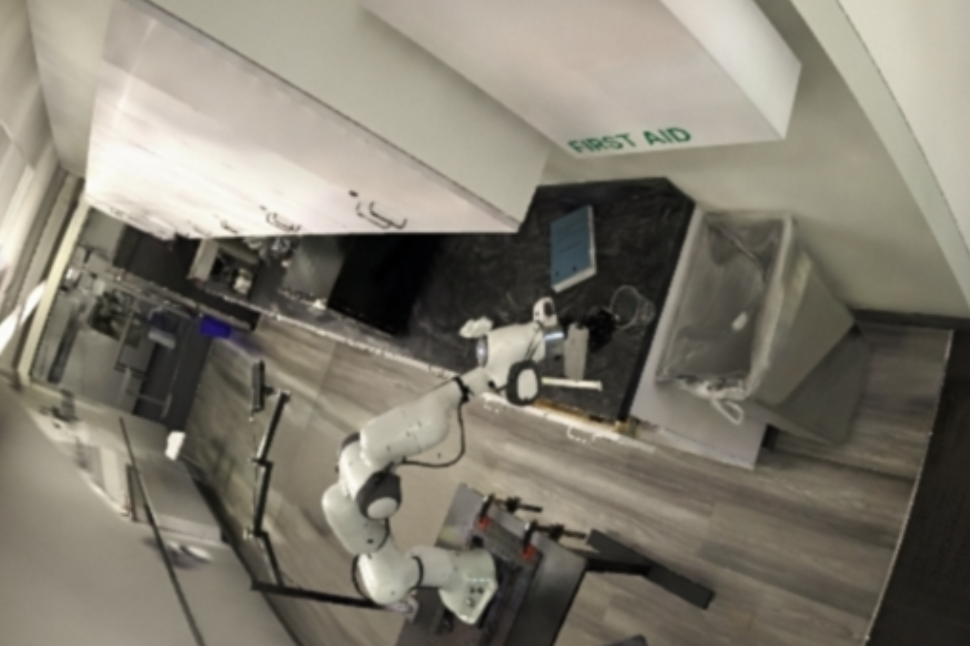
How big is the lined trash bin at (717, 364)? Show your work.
Physical span ~ 50.0 cm
Opposite edges: (701, 398), (757, 213)
Span in pixels = sqrt((757 - 701)**2 + (398 - 213)**2) = 193 px
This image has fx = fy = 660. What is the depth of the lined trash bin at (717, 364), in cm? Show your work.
Distance from the camera = focal length * physical span / span in pixels = 660 * 50.0 / 193 = 171.0 cm
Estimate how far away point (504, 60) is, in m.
1.053
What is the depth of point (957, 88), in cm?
151.3
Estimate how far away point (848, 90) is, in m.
1.038
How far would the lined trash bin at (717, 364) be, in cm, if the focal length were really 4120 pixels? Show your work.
Distance from the camera = focal length * physical span / span in pixels = 4120 * 50.0 / 193 = 1067.4 cm
